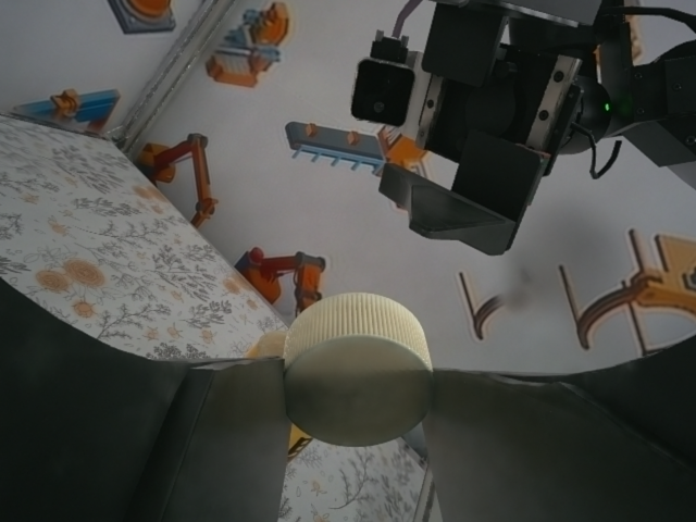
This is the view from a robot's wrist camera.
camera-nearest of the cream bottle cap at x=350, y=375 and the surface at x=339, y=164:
The cream bottle cap at x=350, y=375.
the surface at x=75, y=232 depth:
20.5 in.
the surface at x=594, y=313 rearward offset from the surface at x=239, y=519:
23.5 in.
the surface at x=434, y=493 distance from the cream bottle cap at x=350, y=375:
24.7 in.
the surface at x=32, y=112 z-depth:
26.9 in.
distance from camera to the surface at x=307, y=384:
3.5 in.
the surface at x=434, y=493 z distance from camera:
24.9 in.
